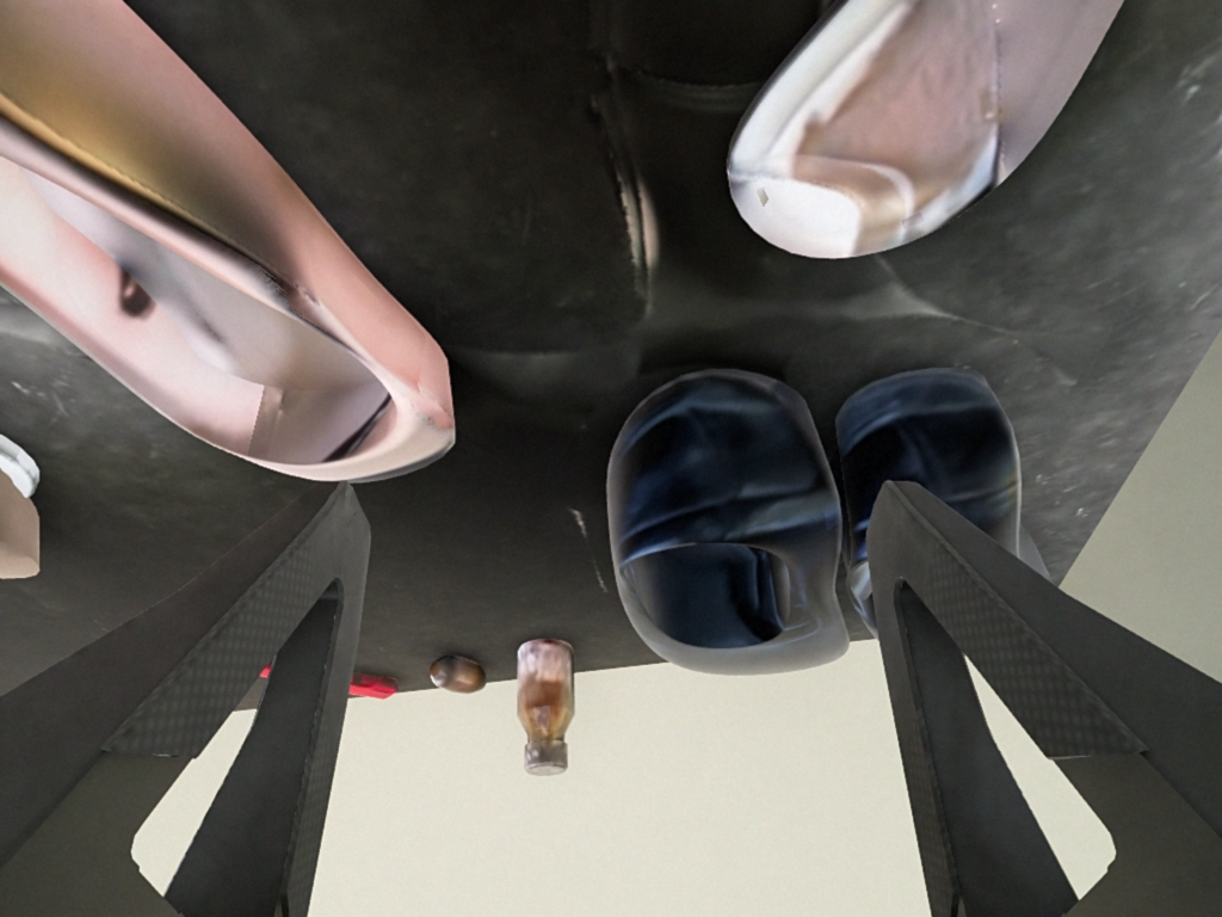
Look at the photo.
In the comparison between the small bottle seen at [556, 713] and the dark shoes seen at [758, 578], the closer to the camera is the dark shoes.
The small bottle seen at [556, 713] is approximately 4 centimetres in width.
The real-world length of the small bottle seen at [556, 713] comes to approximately 6 centimetres.
